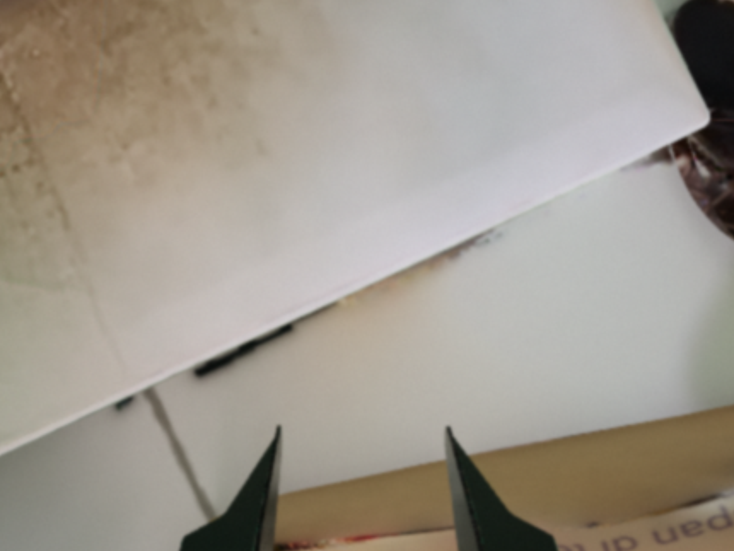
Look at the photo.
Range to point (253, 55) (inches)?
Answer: 7.1 in or so.
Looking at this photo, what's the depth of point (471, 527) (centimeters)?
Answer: About 11.3 cm.
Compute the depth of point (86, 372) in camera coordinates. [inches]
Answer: Close to 6.9 in.
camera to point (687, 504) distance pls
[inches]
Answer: Its depth is about 7.5 in.
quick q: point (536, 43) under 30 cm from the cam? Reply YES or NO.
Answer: YES.
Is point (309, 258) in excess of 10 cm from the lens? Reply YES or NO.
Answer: YES.
